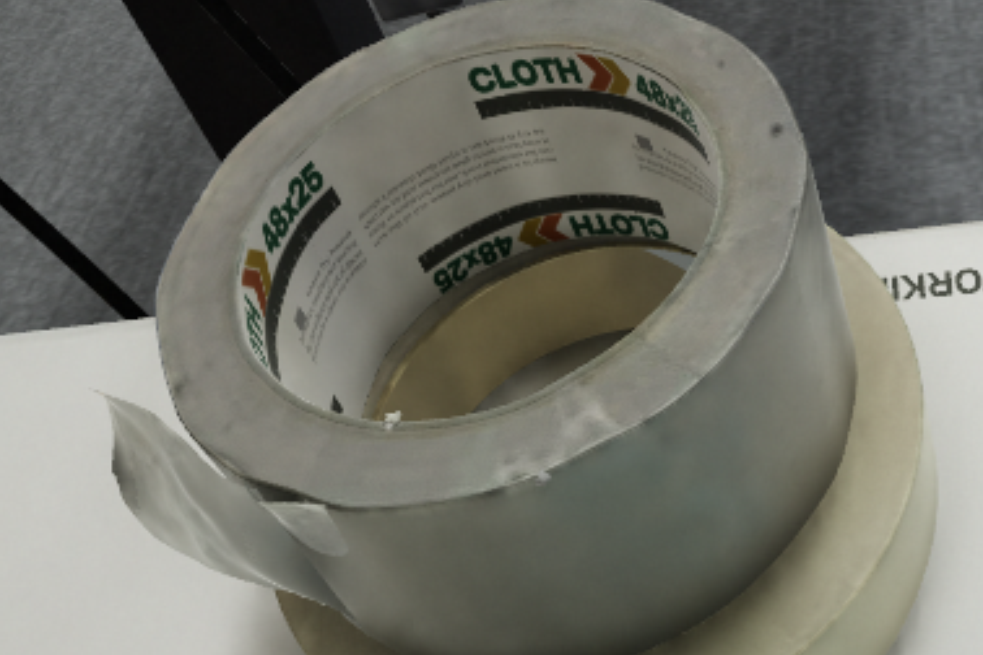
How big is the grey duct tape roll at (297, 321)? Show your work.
Real size ≈ 10.7 cm
Edges: (361, 628), (688, 15)
Size in pixels = √((688 - 361)² + (628 - 15)²) = 695 px
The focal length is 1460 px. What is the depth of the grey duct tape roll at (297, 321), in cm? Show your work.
Distance from the camera = focal length × real size / size in pixels = 1460 × 10.7 / 695 = 22.5 cm
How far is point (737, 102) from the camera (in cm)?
22.3
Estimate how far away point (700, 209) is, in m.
0.255
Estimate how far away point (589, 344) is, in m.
0.294
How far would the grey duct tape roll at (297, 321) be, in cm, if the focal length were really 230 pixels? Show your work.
Distance from the camera = focal length × real size / size in pixels = 230 × 10.7 / 695 = 3.5 cm
